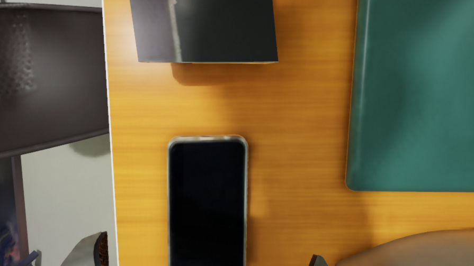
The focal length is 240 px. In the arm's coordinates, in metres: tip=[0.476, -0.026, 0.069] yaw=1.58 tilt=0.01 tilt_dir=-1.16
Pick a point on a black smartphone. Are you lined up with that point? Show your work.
Black smartphone: at (198, 209)
Spot straight below the gripper: (210, 197)
Gap right in the image: about -0.011 m
Gap up in the image: about -0.011 m
Image right, in the arm's axes = (cos(yaw), sin(yaw)) = (cos(1.58), sin(1.58)) = (-0.009, 1.000)
Image up, in the arm's axes = (-sin(yaw), cos(yaw)) = (-1.000, -0.009)
Move = gap right * image right + gap up * image up = -0.011 * (-0.009, 1.000) + (-0.011) * (-1.000, -0.009) = (0.011, -0.011) m
New position = tip + move = (0.476, -0.026) + (0.011, -0.011) = (0.487, -0.037) m
Distance to move = sqrt(0.011^2 + (-0.011)^2) = 0.016 m
Lined up (within 0.02 m)? 0.016 < 0.02, so yes
